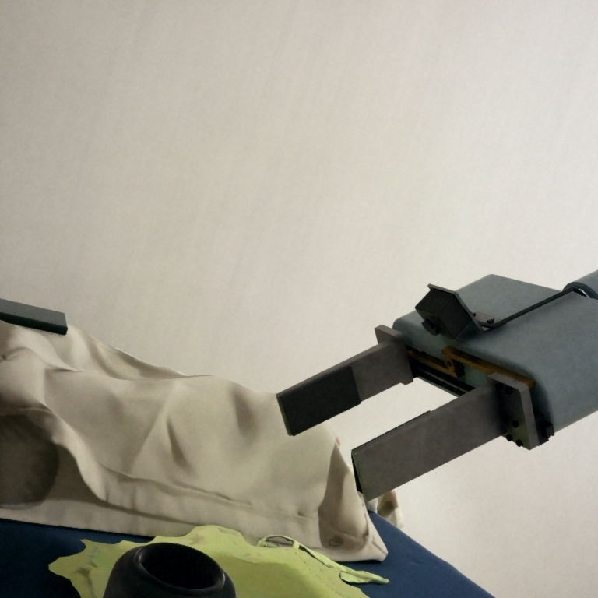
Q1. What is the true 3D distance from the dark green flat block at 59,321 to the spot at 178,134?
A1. 42.9 centimetres.

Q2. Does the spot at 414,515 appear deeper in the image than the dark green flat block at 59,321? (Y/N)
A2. Y.

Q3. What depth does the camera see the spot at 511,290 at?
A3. 51.3 centimetres.

